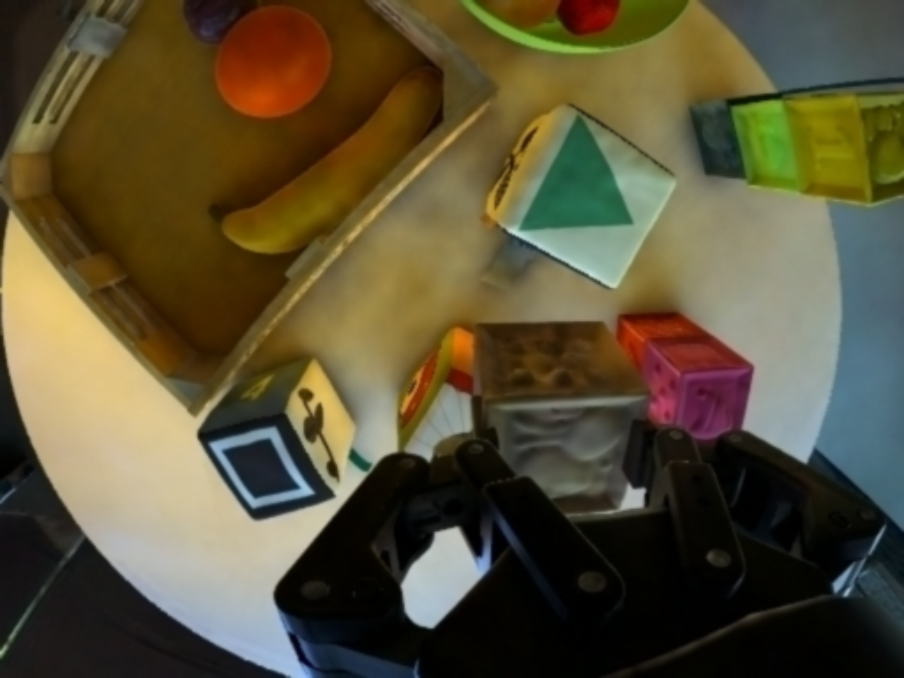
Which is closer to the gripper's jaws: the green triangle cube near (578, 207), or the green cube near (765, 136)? The green triangle cube
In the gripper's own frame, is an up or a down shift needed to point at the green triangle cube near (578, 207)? Up
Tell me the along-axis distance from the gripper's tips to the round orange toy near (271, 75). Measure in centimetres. 8.5 cm
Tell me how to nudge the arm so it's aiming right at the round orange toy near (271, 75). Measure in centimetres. 13.5 cm to the left and 15.6 cm up
